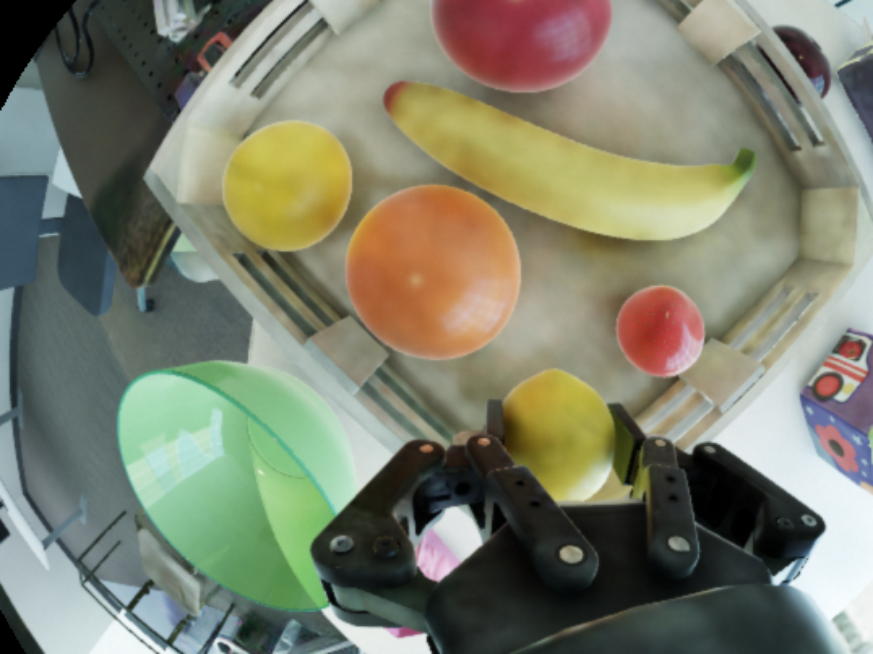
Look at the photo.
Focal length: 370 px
To be in line with the green bowl at pixel (252, 429), the fingertips should slide 19.1 cm left.
The camera sees the green bowl at pixel (252, 429) at a depth of 21.9 cm.
